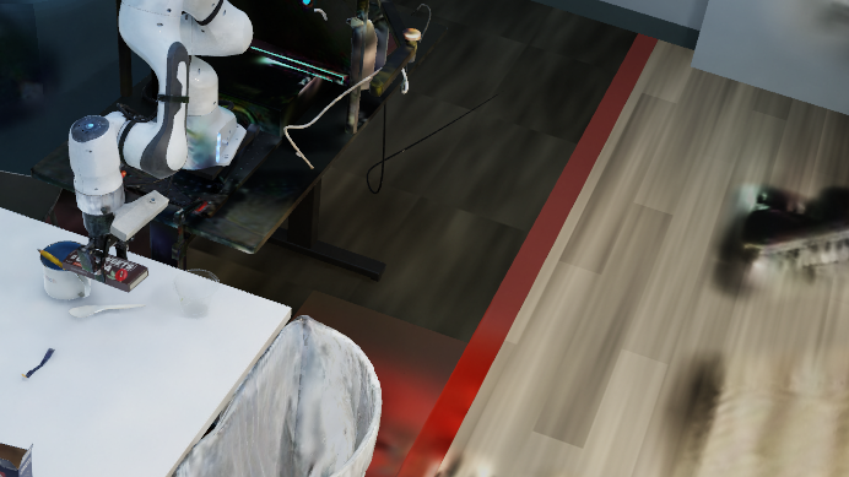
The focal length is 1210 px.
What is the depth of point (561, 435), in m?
3.457
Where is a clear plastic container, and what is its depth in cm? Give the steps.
Pixel: (193, 309)
Edges: (183, 313), (201, 269)
Apparent size = sqrt((201 - 183)**2 + (313 - 269)**2) = 48 px
Actual size ~ 10.1 cm
Distance = focal length * actual size / apparent size = 1210 * 10.1 / 48 = 254.6 cm
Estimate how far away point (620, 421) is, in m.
3.544
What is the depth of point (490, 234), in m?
4.120
